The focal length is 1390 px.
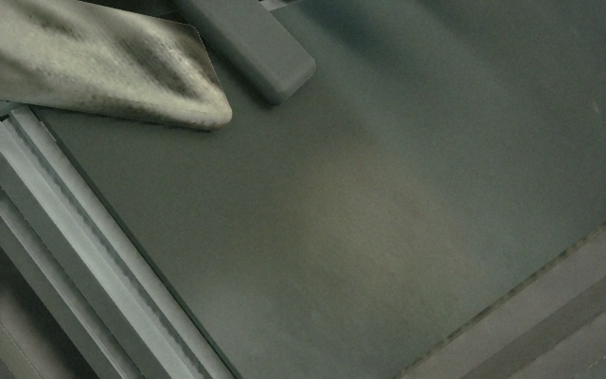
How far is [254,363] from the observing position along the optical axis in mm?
540

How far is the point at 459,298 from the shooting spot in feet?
2.19

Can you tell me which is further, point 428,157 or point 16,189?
point 428,157

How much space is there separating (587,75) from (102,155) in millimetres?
483

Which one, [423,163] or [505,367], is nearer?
[505,367]

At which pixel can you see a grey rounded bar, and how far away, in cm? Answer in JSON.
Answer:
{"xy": [276, 81], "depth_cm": 64.7}

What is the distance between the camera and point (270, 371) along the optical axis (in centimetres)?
54.4

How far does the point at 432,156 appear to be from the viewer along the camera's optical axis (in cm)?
73.3

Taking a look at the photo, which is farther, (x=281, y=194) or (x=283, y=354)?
(x=281, y=194)

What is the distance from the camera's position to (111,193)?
1.780ft

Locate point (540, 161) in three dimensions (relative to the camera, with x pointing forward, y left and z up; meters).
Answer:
(0.817, -0.140, 0.016)

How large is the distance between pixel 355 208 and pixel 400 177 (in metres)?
0.05

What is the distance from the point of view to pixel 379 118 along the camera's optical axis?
719 millimetres

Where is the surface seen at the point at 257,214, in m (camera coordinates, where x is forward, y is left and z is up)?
(0.599, 0.020, -0.011)

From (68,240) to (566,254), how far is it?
0.20 m

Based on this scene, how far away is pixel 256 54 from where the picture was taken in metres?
0.65

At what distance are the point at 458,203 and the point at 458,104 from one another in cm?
8.7

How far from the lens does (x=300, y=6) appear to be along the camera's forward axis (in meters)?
0.73
